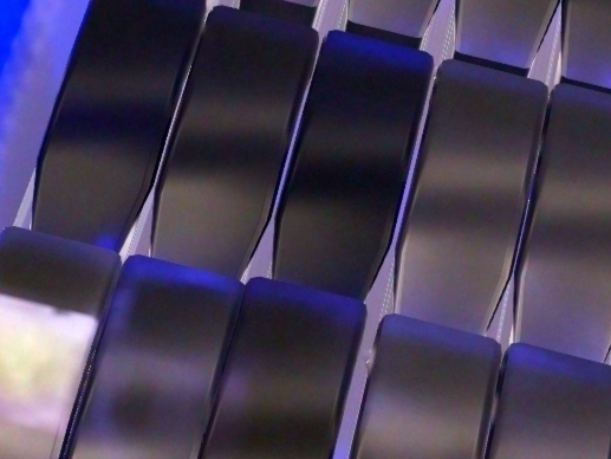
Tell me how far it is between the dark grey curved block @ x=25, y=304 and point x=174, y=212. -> 57 mm
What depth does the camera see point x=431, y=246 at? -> 700 mm
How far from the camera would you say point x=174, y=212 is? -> 698 mm
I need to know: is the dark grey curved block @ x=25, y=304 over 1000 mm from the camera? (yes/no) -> No
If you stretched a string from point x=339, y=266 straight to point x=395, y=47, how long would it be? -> 56 mm
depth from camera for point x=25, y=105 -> 729 mm
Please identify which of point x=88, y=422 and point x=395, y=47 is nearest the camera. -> Point x=88, y=422
